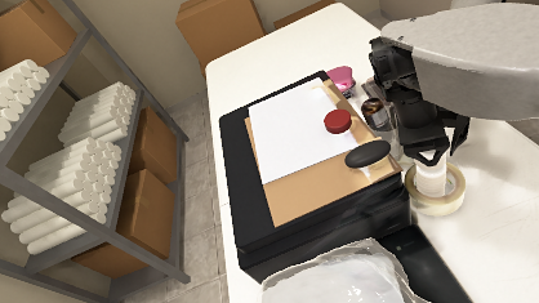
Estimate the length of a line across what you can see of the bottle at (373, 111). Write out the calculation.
Actual size ≈ 7.9 cm
Opposite edges: (368, 98), (381, 131)
Size in the image = √((381 - 368)² + (131 - 98)²) = 35 px
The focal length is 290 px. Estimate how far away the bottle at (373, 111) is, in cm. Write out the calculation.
Depth = focal length · actual size / size in the image = 290 · 7.9 / 35 = 65.5 cm
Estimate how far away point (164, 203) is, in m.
1.69
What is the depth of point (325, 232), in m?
0.53
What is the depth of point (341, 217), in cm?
52.8
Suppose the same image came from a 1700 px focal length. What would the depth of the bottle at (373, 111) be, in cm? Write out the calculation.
Depth = focal length · actual size / size in the image = 1700 · 7.9 / 35 = 383.7 cm
